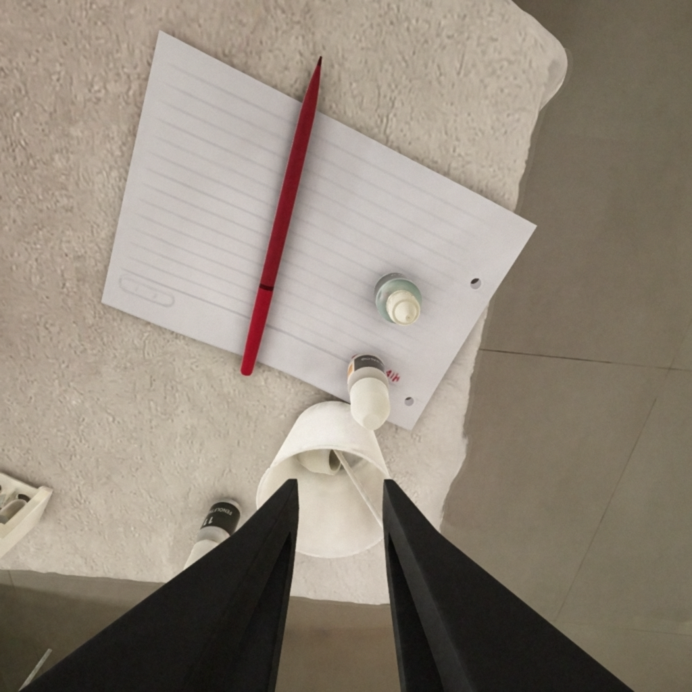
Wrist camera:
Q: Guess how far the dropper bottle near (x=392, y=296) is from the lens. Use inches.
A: Somewhere near 6.0 inches.
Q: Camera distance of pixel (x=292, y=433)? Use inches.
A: It's about 7.4 inches away.
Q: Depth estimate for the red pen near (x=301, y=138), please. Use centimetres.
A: About 16.0 centimetres.
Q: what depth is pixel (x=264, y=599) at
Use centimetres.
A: Around 8.4 centimetres.
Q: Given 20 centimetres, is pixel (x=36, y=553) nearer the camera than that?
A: no
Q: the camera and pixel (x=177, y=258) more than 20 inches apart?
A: no
